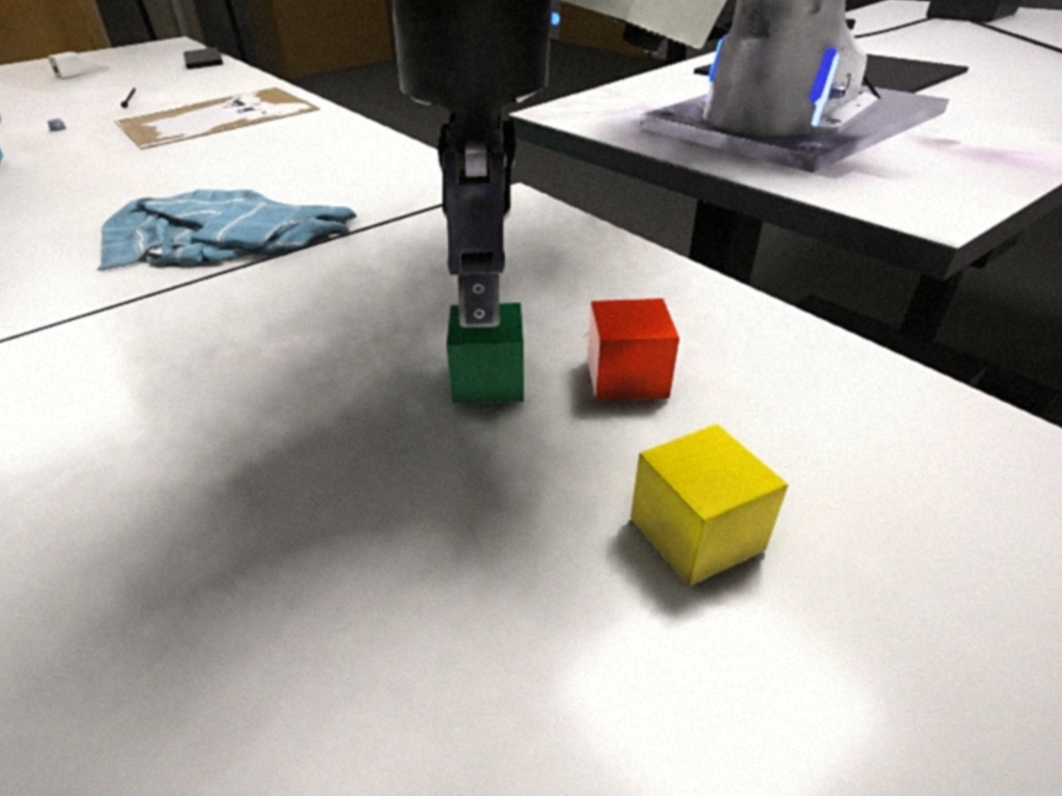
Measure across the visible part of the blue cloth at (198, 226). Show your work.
Real size ≈ 28.0 cm
Edges: (102, 233), (356, 215)
Size in pixels = √((356 - 102)² + (233 - 215)²) = 255 px
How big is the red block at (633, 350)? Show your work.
Real size ≈ 6.7 cm
Edges: (633, 300), (633, 399)
Size in pixels = 399 - 300 = 99 px
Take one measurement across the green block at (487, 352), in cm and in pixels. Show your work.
Real size ≈ 4.9 cm
Edges: (446, 352), (523, 352)
Size in pixels = 523 - 446 = 77 px
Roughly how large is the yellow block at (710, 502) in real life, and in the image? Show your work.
Real size ≈ 7.3 cm
Edges: (661, 444), (755, 555)
Size in pixels = √((755 - 661)² + (555 - 444)²) = 145 px
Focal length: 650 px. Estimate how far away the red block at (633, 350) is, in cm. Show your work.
Distance = focal length × real size / size in pixels = 650 × 6.7 / 99 = 44.0 cm
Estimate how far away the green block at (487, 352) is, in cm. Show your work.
Distance = focal length × real size / size in pixels = 650 × 4.9 / 77 = 41.4 cm
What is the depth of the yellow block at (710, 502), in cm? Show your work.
Distance = focal length × real size / size in pixels = 650 × 7.3 / 145 = 32.7 cm
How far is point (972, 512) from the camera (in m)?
0.342
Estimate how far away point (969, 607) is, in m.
0.299
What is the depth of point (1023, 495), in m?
0.349
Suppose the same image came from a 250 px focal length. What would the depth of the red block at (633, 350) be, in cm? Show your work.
Distance = focal length × real size / size in pixels = 250 × 6.7 / 99 = 16.9 cm
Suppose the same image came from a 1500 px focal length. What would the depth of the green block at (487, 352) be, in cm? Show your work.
Distance = focal length × real size / size in pixels = 1500 × 4.9 / 77 = 95.5 cm
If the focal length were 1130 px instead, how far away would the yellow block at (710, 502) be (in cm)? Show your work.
Distance = focal length × real size / size in pixels = 1130 × 7.3 / 145 = 56.9 cm
